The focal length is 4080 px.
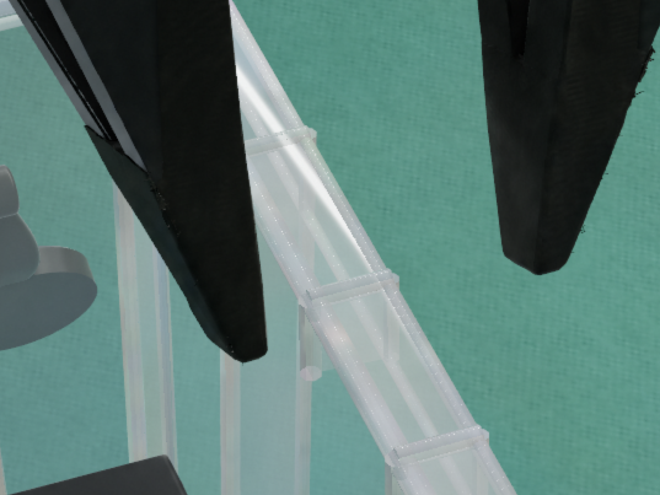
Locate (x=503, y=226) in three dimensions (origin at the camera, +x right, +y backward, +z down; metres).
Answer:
(0.021, -0.498, -0.003)

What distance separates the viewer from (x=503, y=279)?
2.450 feet

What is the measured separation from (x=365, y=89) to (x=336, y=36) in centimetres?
1.7

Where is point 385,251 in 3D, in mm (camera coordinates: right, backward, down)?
(10, -753, 1)

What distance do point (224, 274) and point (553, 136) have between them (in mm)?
43

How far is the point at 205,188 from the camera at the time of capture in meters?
0.462

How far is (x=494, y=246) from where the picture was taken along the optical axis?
75.4 cm

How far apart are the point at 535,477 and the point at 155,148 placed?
0.867ft

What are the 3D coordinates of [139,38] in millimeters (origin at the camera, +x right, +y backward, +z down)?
(-21, -446, -23)

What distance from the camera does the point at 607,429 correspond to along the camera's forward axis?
2.356 feet

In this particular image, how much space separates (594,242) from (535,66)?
276 millimetres

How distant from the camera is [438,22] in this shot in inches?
31.57

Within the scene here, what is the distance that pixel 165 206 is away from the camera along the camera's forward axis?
0.461 meters

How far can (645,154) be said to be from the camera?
77.3 centimetres

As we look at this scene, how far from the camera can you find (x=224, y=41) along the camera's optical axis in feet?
1.477

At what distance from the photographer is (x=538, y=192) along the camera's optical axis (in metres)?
0.485

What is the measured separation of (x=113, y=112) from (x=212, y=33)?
1.5 cm
